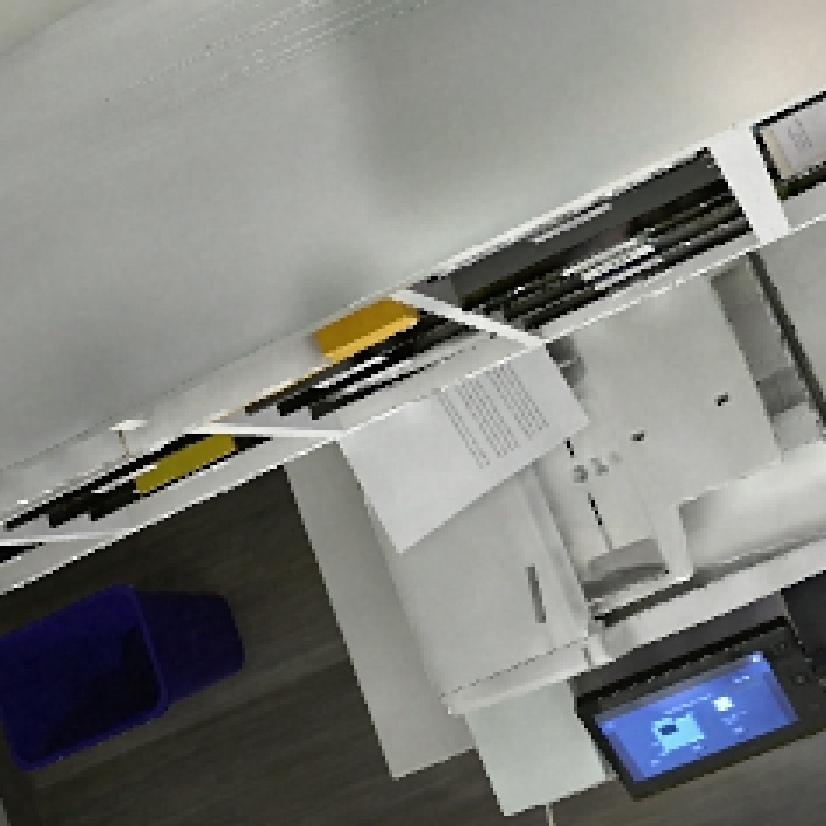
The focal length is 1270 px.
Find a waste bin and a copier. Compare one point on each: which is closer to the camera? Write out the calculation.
Waste bin: at (166, 670), depth ~ 247.4 cm
Copier: at (575, 537), depth ~ 152.4 cm
Depths: 152.4 < 247.4
Answer: copier
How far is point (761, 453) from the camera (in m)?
1.45
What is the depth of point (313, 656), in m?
2.77
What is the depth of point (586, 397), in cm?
152.7
